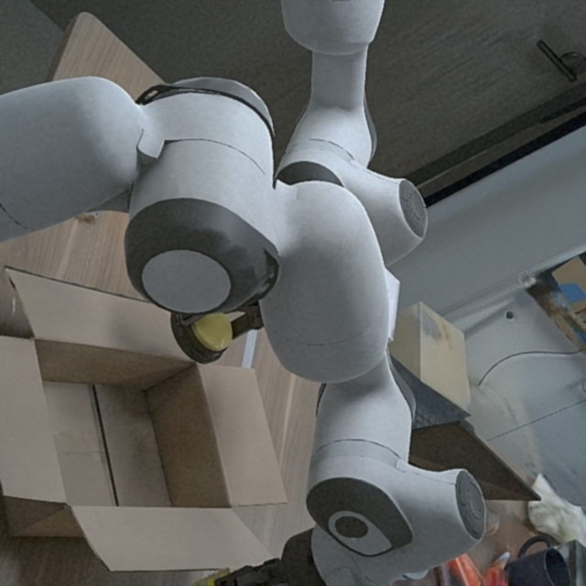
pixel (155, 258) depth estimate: 4 feet
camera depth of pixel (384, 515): 4 feet
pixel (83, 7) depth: 12 feet
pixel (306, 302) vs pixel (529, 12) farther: Pixel (529, 12)
